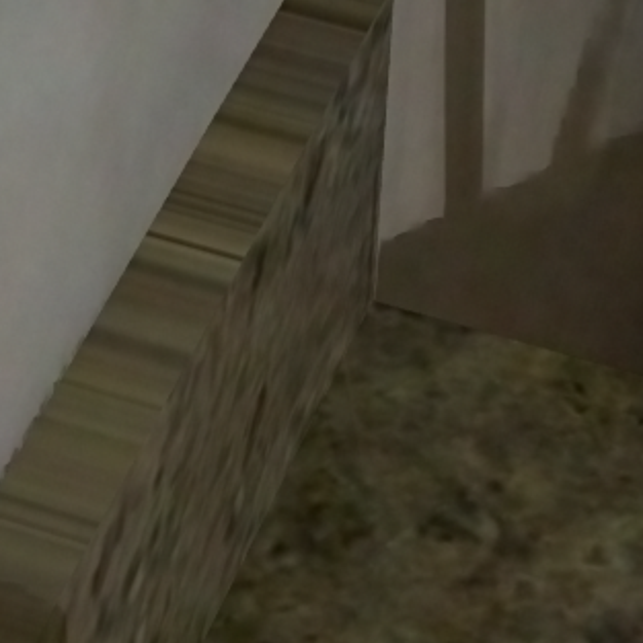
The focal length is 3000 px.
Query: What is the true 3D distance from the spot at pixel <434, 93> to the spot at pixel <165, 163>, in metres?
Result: From the spot at pixel <434, 93> to the spot at pixel <165, 163> it is 0.19 meters.
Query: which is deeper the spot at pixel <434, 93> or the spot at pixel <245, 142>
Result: Of the two, the spot at pixel <434, 93> and the spot at pixel <245, 142>, the farther is the spot at pixel <434, 93>.
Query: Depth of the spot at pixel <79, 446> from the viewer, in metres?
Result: In this image, the depth of the spot at pixel <79, 446> is roughly 0.43 meters.
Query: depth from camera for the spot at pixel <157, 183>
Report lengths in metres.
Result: Looking through the camera, the spot at pixel <157, 183> is about 0.46 meters away.
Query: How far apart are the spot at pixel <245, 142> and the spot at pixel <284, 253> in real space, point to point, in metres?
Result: Measured in 3D, the distance from the spot at pixel <245, 142> to the spot at pixel <284, 253> is 0.02 meters.
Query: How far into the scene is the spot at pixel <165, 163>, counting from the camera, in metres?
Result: Seen from the camera, the spot at pixel <165, 163> lies at a depth of 0.47 meters.
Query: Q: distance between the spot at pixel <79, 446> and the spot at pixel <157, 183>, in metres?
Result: As the crow flies, the spot at pixel <79, 446> to the spot at pixel <157, 183> is 0.05 meters.
